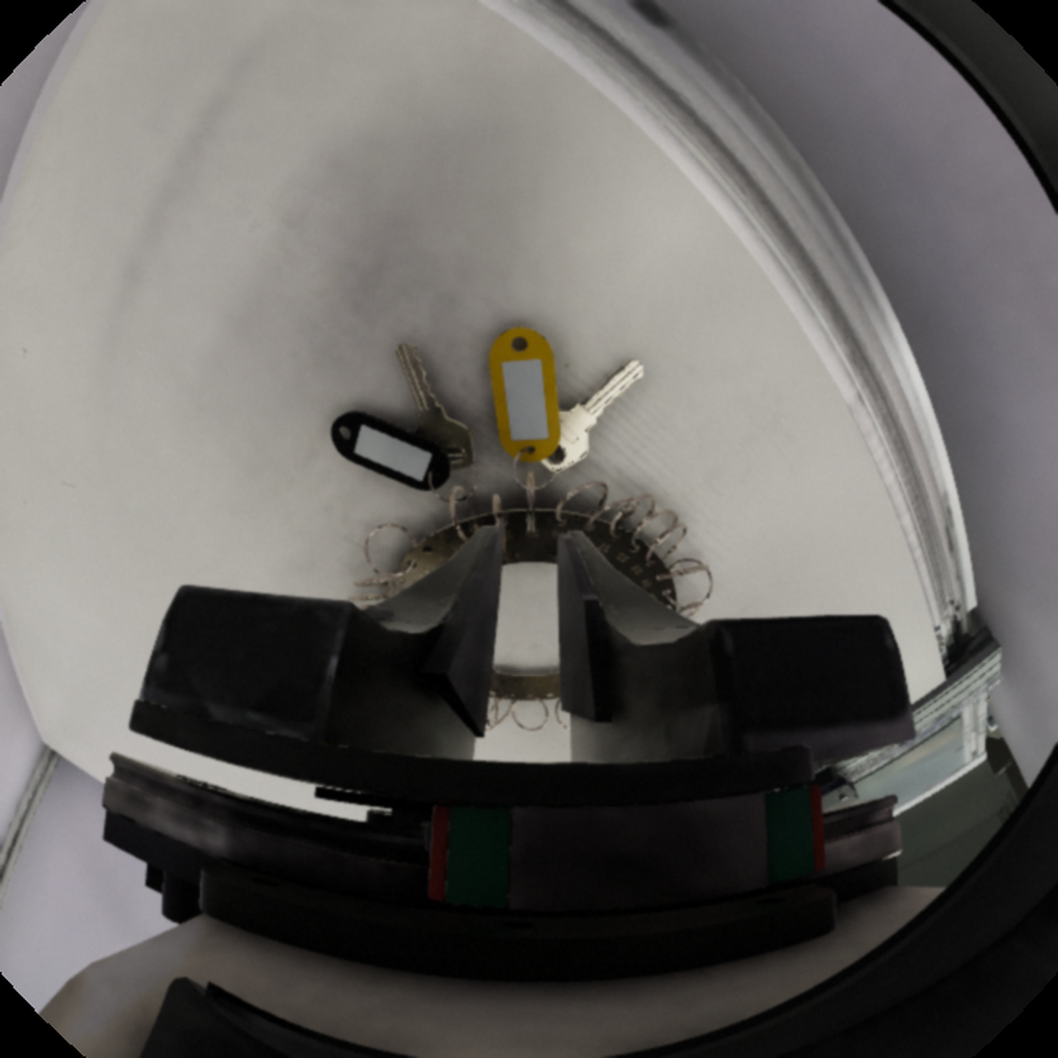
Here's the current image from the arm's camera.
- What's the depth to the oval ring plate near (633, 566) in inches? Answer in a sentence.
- It's roughly 7.8 inches from the lens.
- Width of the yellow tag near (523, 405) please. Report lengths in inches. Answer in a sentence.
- It's about 0.8 inches across.
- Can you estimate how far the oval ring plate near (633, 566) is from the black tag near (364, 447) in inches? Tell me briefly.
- About 4.7 inches.
